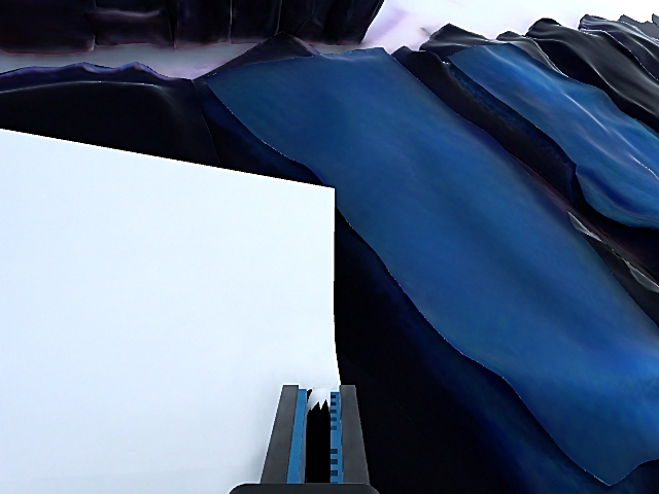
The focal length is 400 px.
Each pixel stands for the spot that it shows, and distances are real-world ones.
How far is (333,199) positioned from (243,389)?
0.125 metres

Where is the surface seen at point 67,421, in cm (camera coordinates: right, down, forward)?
(-9.5, 6.3, 14.4)

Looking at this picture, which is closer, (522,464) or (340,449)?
(340,449)

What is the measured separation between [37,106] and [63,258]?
0.435 feet

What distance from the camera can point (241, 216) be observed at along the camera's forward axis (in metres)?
0.220

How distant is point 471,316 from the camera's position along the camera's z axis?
26.0 cm

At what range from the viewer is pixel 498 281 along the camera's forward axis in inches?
11.46

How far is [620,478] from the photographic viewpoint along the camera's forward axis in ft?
0.725

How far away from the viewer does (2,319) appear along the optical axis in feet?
0.525

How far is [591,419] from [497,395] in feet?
0.177

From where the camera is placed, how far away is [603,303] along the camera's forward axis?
0.320m

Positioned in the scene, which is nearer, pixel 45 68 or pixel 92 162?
pixel 92 162

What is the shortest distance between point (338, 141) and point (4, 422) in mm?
258

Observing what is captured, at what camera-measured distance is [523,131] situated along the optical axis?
0.492 metres

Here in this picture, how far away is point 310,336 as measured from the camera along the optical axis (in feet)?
0.608

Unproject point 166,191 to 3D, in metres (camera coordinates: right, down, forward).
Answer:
(-0.089, -0.030, 0.218)

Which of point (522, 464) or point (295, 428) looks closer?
point (295, 428)
